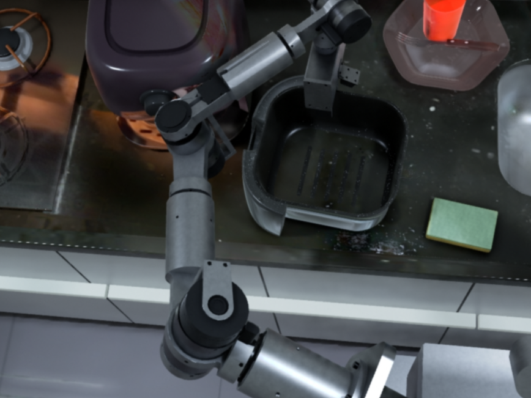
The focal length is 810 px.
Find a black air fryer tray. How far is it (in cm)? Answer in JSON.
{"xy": [284, 117], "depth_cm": 148.2}
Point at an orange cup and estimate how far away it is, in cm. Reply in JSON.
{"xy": [437, 14], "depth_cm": 146.2}
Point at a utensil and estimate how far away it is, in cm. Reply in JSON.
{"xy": [475, 47], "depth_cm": 151.8}
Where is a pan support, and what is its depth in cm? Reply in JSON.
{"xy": [37, 14], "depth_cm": 161.9}
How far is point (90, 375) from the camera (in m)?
2.19
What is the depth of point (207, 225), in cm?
108.9
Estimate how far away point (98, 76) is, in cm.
130.7
